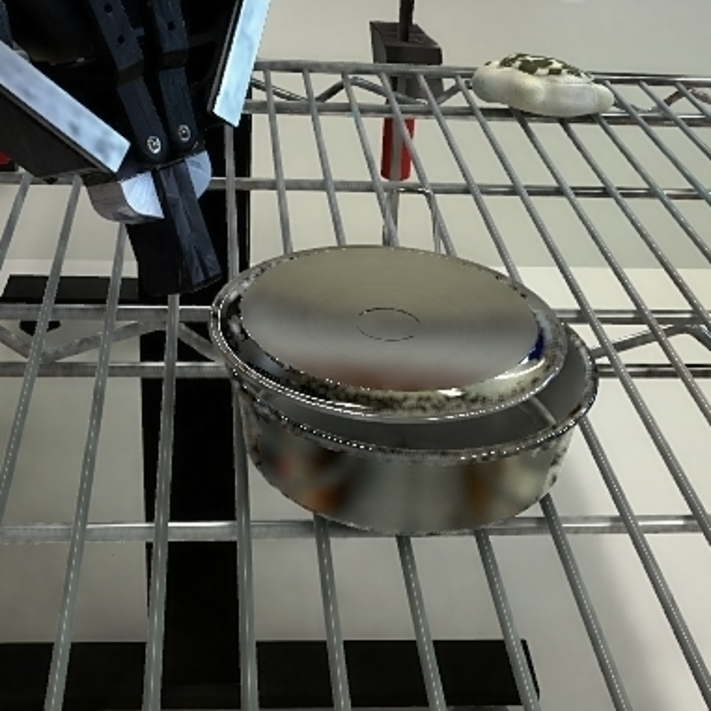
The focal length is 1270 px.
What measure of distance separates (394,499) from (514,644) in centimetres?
4.5

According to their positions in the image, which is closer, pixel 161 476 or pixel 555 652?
pixel 161 476

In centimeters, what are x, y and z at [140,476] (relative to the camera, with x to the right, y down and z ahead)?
(-25.9, 14.6, 154.8)

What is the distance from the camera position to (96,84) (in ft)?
1.160

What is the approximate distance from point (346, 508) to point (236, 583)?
31.77 inches

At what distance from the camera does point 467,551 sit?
1.460 meters

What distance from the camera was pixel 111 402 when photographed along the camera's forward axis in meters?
1.688

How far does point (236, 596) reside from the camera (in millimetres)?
1106

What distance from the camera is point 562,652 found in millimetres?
1325

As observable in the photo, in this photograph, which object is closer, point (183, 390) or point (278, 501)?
point (183, 390)

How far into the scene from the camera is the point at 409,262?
14.97 inches

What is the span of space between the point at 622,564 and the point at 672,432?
0.310m

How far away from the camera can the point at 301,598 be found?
137.4cm

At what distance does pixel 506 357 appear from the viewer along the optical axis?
1.096 ft

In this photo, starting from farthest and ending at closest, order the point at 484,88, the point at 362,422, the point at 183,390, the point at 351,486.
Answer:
the point at 183,390 > the point at 484,88 > the point at 362,422 > the point at 351,486

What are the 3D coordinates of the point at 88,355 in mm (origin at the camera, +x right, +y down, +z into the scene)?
(-373, 0, 1789)

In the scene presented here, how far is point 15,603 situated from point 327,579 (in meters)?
1.114
